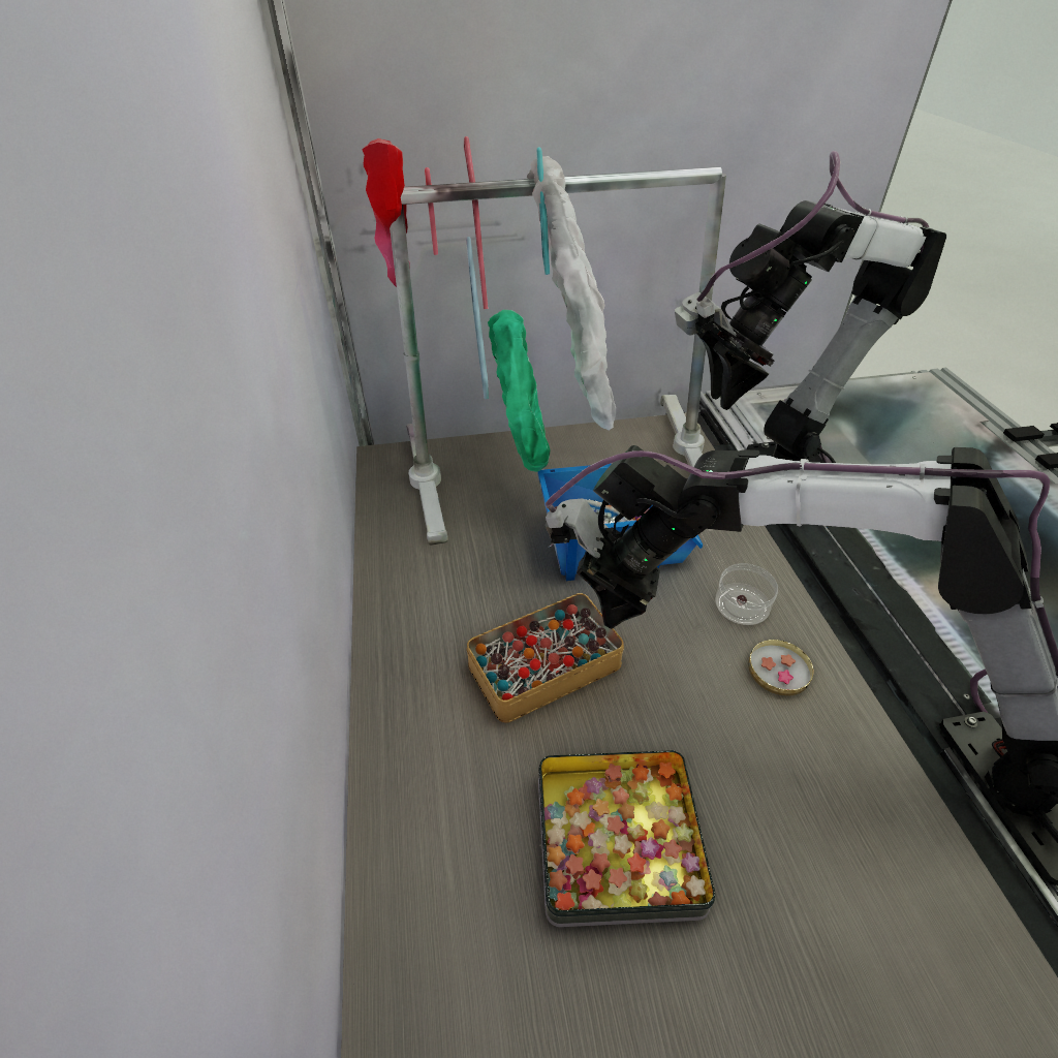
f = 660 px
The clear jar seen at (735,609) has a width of 7.9 cm.
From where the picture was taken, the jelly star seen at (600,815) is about 76.1 cm away.
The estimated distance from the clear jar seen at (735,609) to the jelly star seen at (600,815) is 36.7 cm.
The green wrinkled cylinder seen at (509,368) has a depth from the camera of 96.9 cm.
